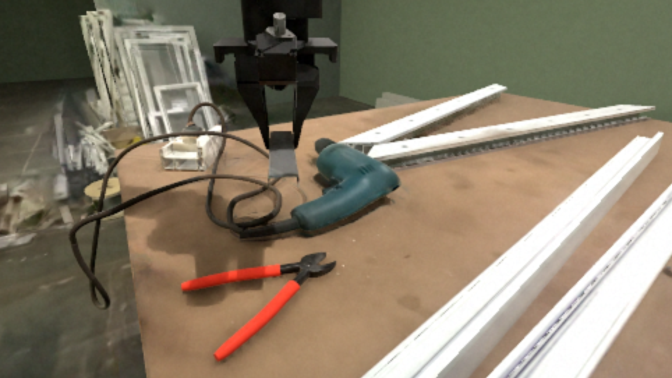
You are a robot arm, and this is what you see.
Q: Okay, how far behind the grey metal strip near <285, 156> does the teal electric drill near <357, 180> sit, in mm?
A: 139mm
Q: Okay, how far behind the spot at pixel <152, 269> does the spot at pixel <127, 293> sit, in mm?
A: 961mm
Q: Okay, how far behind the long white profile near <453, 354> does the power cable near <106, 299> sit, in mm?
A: 280mm
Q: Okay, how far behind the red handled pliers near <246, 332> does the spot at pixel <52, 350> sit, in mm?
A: 802mm
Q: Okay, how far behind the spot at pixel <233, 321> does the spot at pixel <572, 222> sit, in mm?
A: 57mm
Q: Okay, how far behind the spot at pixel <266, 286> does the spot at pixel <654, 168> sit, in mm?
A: 289mm
